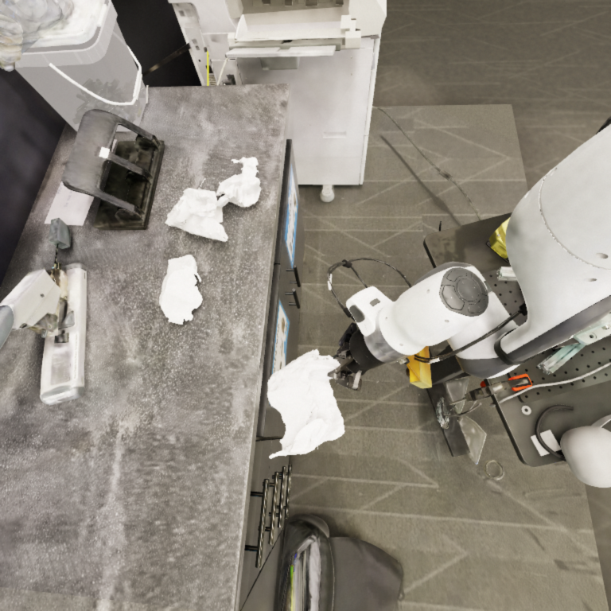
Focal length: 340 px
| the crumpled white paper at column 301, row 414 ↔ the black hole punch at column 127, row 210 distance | 0.592 m |
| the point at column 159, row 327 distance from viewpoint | 0.729 m |
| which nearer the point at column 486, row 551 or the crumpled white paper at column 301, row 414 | The crumpled white paper at column 301, row 414 |
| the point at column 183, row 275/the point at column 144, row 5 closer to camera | The point at column 183, row 275 |
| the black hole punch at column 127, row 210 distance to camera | 0.771 m |
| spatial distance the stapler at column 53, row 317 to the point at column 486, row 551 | 1.579 m |
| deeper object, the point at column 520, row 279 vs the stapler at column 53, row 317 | The stapler at column 53, row 317 |
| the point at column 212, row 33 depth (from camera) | 1.149 m |
